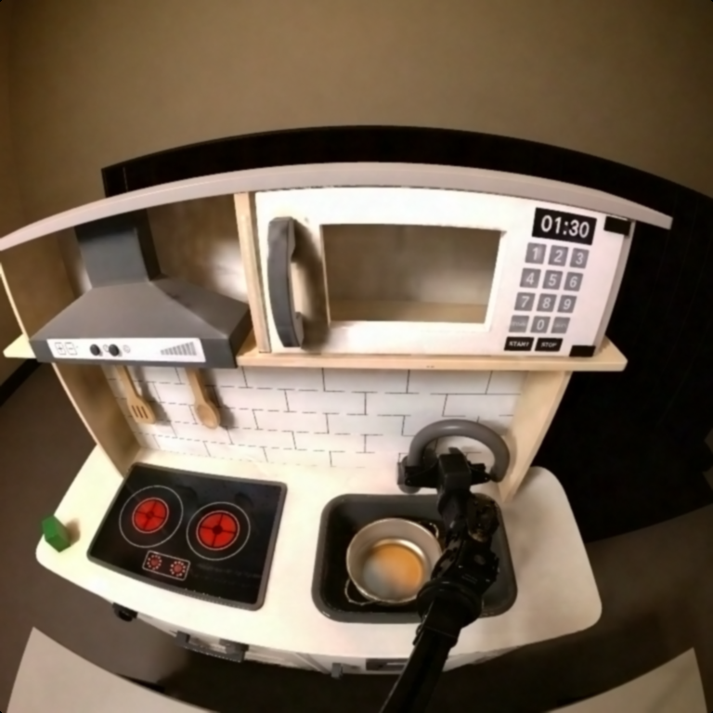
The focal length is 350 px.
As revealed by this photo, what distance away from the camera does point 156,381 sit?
0.423 metres

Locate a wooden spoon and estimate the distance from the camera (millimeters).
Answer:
(210,416), 426 millimeters

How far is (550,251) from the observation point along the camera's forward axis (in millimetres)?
208

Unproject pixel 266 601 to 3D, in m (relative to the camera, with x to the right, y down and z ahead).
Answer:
(-0.103, 0.281, 0.321)

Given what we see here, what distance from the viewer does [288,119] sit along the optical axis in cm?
122.5

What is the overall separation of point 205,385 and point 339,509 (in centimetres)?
24.2

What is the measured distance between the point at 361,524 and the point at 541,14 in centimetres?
196.4

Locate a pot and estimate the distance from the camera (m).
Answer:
[403,555], 0.427 m

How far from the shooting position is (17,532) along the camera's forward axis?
749mm

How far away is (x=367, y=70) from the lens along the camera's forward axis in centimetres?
109.2

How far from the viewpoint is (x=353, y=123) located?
1.232 metres

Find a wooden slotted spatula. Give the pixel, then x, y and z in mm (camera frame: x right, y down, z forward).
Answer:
(142, 414), at (-309, 84, 431)

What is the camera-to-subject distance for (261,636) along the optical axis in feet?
0.930

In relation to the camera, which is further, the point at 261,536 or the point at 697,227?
the point at 697,227

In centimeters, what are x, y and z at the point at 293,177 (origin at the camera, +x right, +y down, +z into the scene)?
(-3.9, -11.0, 19.2)

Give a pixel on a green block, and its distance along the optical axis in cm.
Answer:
[59, 536], 31.6 cm

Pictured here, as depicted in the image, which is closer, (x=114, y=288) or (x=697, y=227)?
(x=114, y=288)

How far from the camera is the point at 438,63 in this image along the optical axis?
1.052m

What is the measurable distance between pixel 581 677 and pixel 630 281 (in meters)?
1.315

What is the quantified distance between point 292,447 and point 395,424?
15.2 centimetres

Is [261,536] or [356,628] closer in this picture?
[356,628]

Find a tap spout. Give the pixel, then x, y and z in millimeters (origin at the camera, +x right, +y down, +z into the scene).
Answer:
(497, 440), at (158, 95, 361)
